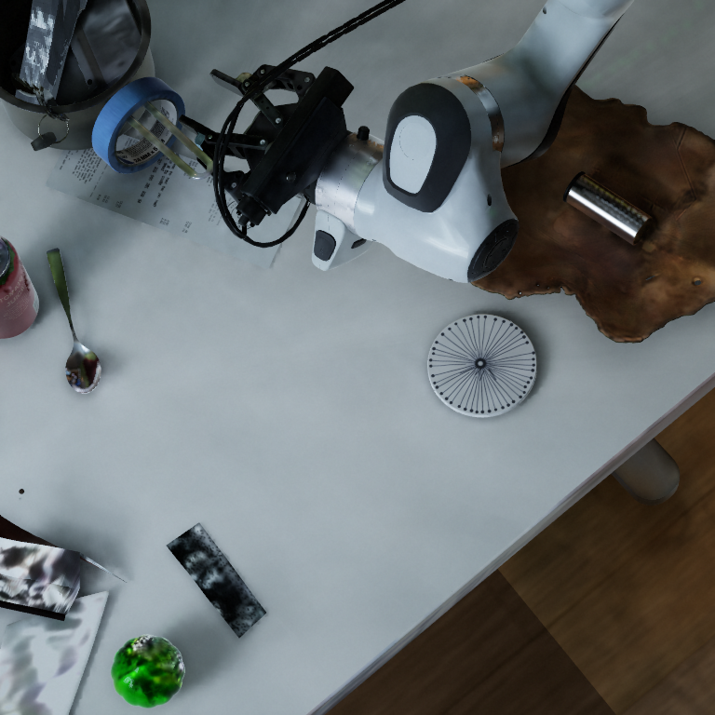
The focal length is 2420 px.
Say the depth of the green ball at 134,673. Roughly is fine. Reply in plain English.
The distance from the camera to the green ball at 134,673 is 2.1 m.
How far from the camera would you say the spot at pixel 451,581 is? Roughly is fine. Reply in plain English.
Relative to the camera, the spot at pixel 451,581 sits at a depth of 2.2 m.
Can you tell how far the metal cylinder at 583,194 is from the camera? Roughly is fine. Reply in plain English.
In this image, the depth of the metal cylinder at 583,194 is roughly 2.3 m.
